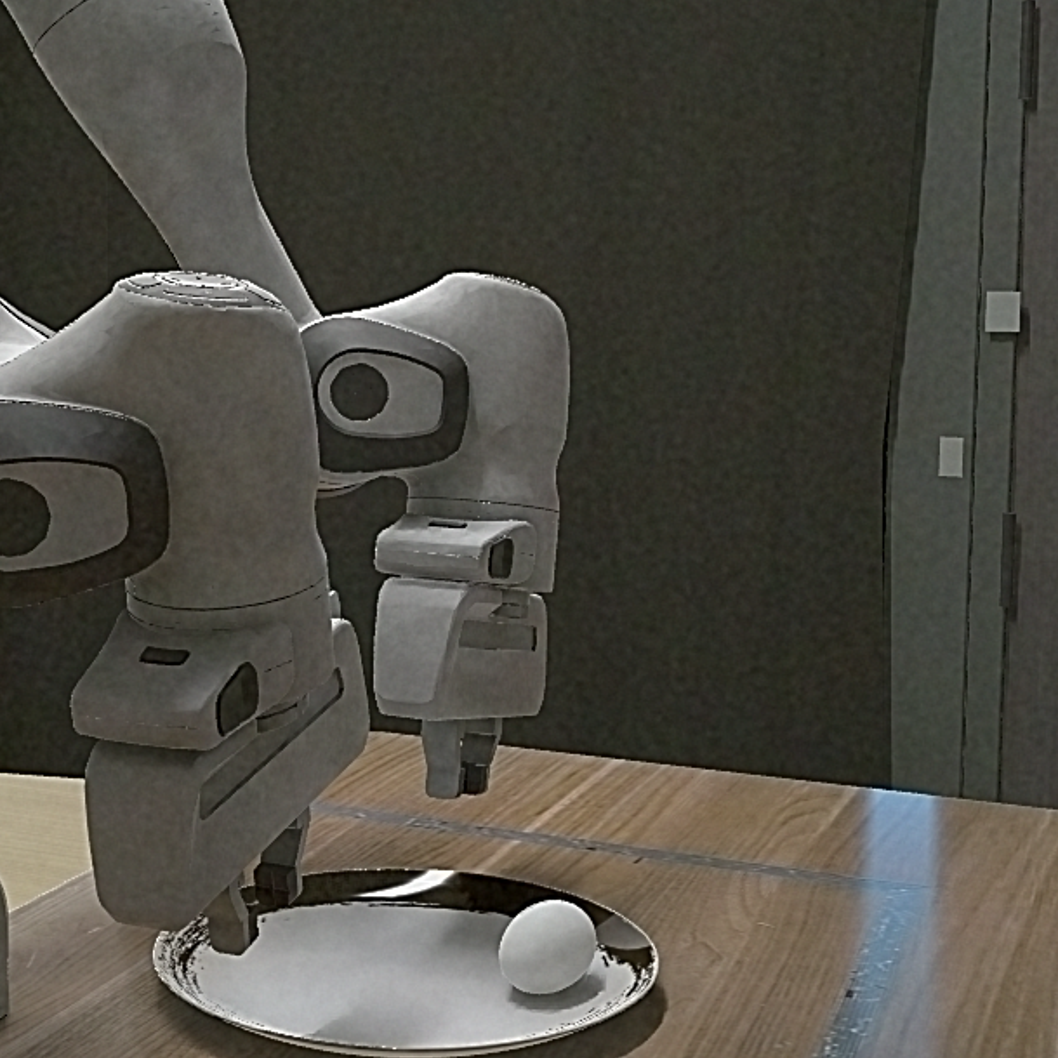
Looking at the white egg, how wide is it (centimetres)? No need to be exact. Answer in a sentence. My estimate is 5 cm.
